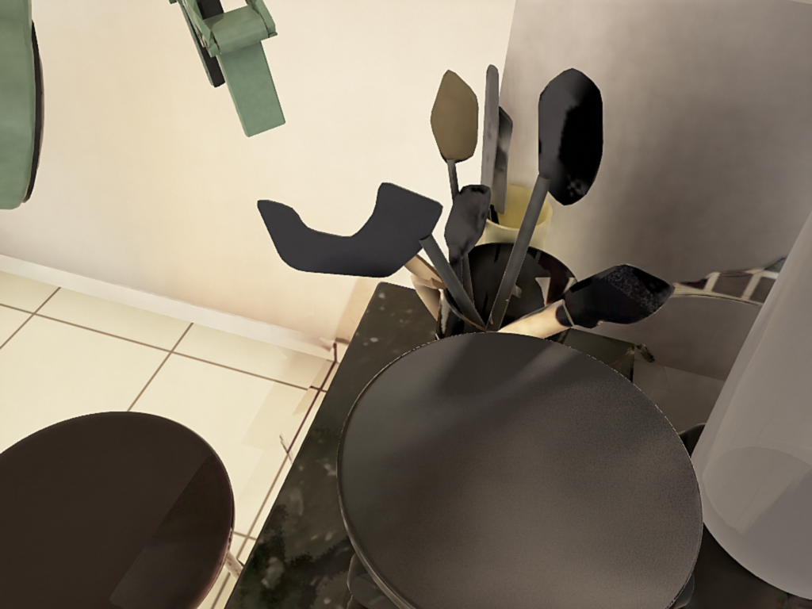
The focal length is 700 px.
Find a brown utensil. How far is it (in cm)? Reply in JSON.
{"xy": [462, 135], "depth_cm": 48.2}
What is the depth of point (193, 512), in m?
0.964
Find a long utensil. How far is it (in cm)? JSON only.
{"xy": [489, 159], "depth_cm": 56.1}
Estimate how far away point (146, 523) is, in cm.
94.7
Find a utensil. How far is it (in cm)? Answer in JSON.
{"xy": [622, 294], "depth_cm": 43.8}
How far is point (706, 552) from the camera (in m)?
0.491
